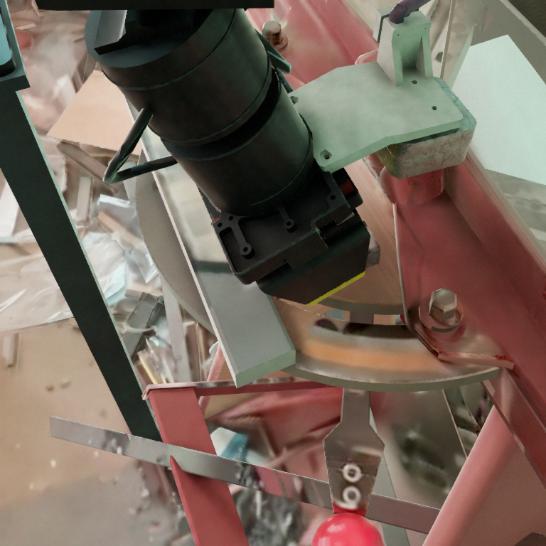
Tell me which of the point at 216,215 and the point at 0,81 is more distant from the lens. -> the point at 0,81
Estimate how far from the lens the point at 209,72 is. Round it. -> 0.26 m
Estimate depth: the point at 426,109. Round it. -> 0.34 m
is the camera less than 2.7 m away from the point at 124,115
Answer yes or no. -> yes
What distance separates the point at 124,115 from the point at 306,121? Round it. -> 1.36 m
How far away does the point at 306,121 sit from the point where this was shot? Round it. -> 0.34 m
